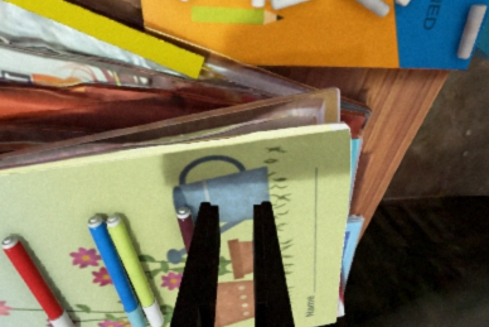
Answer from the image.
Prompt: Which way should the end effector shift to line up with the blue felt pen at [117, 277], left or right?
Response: left

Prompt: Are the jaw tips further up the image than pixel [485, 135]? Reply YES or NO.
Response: NO

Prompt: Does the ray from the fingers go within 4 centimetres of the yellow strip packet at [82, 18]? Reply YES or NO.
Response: NO

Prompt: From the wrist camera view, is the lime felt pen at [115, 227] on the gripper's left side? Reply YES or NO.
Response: YES

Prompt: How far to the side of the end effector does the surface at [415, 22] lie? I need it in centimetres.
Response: 12.2 centimetres right

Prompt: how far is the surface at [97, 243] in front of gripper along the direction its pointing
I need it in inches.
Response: 0.7 inches

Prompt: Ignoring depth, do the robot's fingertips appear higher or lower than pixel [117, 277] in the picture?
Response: higher

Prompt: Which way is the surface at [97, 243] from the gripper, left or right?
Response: left

